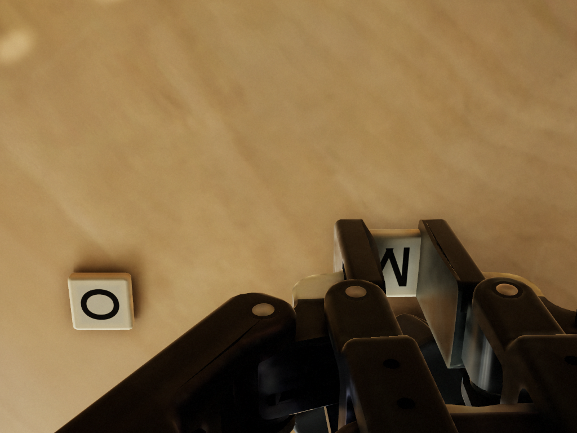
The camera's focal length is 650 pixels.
[request] What is the distance between the camera and point (x=535, y=419)? Use centimetres.
[reply] Roughly 9.5 cm from the viewpoint.
[request] Depth to the letter tile at (x=94, y=303), please. Use centimetres.
[reply] Somewhere near 20.0 cm.
[request] The letter tile at (x=94, y=303) to point (x=433, y=216), how far? Use centimetres.
[reply] About 10.7 cm, straight-line.
[request] Estimate the camera's range to point (x=143, y=302). Use centimetres.
[reply] Roughly 20.5 cm.
[request] Is the camera more than 33 cm away from point (x=12, y=272)? Answer yes or no.
[reply] No.
[request] Which is further off, point (x=457, y=22) or point (x=364, y=308)?
[reply] Point (x=457, y=22) is further away.
[request] Which has the larger depth value, point (x=432, y=330) or point (x=433, y=216)?
[reply] The farther one is point (x=433, y=216).
[request] What's the spatial distance between point (x=12, y=272) and point (x=535, y=419)? Use centimetres.
[reply] Close to 16.0 cm.
